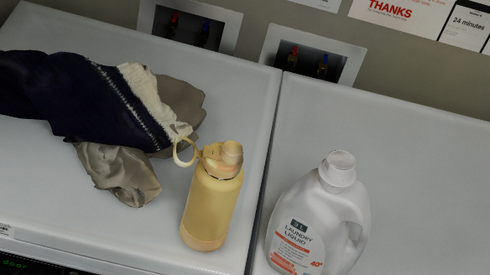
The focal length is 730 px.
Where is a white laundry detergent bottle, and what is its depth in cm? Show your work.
Location: (334, 200)
Opposite edges: (273, 210), (369, 234)
Size in pixels = √((369 − 273)² + (234 − 210)²) = 99 px
Actual size ≈ 18.2 cm
Depth = focal length × actual size / size in pixels = 730 × 18.2 / 99 = 134.2 cm
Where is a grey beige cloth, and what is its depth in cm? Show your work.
Location: (125, 178)
Opposite edges: (120, 201), (122, 146)
Size in pixels = √((122 − 120)² + (201 − 146)²) = 55 px
Actual size ≈ 11.4 cm
Depth = focal length × actual size / size in pixels = 730 × 11.4 / 55 = 151.3 cm
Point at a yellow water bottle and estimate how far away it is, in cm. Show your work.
Location: (206, 218)
Opposite edges: (187, 200), (233, 212)
Size in pixels = √((233 − 187)² + (212 − 200)²) = 48 px
Actual size ≈ 8.8 cm
Depth = focal length × actual size / size in pixels = 730 × 8.8 / 48 = 133.8 cm
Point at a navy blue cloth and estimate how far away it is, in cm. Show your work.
Location: (132, 96)
Opposite edges: (74, 142), (85, 57)
Size in pixels = √((85 − 74)² + (142 − 57)²) = 86 px
Actual size ≈ 17.9 cm
Depth = focal length × actual size / size in pixels = 730 × 17.9 / 86 = 151.9 cm
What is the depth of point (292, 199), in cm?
132.9
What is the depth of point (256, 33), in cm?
198.6
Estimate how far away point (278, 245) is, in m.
1.39
